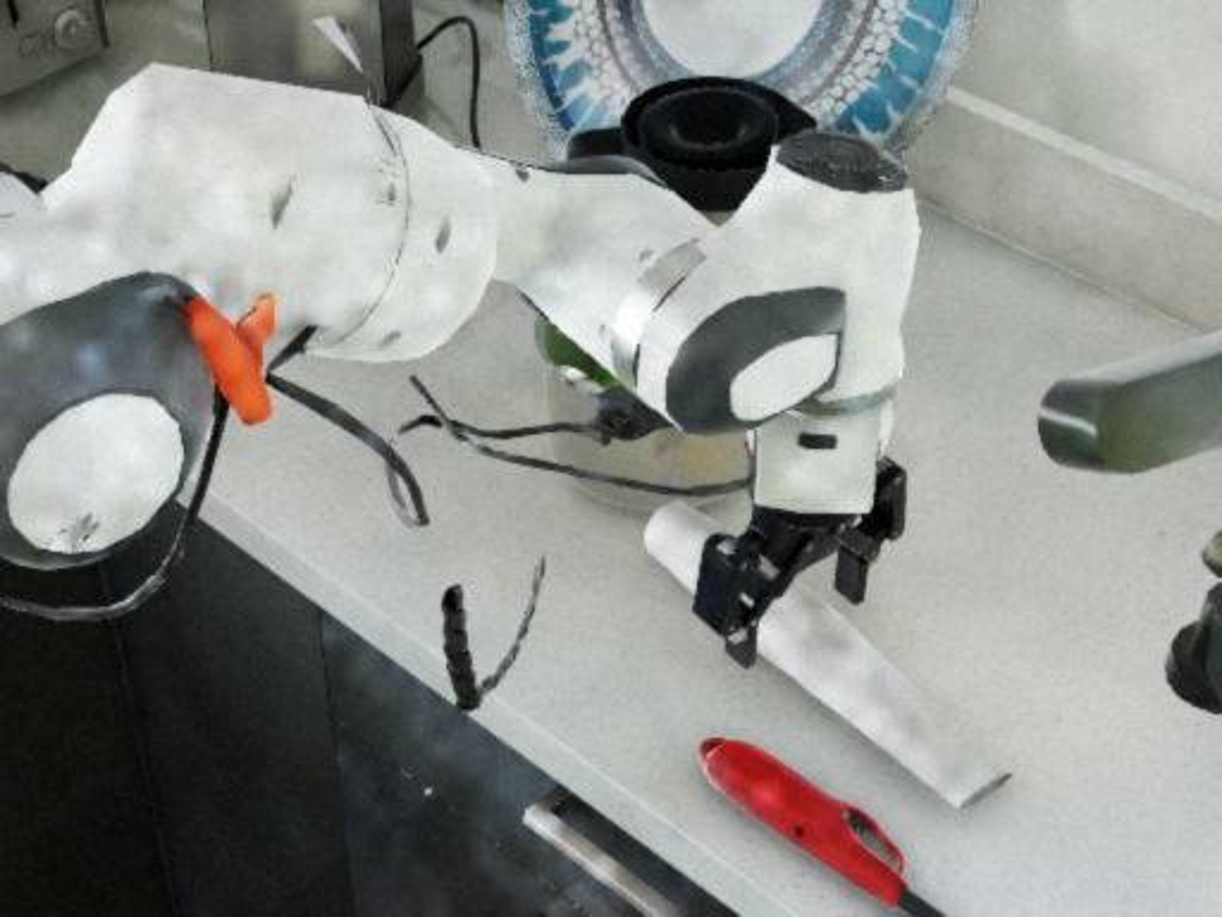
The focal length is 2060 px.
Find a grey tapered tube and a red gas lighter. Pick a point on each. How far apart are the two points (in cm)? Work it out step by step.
Grey tapered tube: pixel (867, 677), depth ≈ 124.0 cm
Red gas lighter: pixel (753, 791), depth ≈ 119.6 cm
Offset across the image ≈ 9.5 cm
Depth offset = 124.0 - 119.6 = 4.4 cm
Distance = sqrt(offset across the image^2 + depth offset^2) = sqrt(9.5^2 + 4.4^2) = 10.5 cm
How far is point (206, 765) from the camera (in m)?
1.75
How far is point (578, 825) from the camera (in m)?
1.34
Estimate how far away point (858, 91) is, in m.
1.57
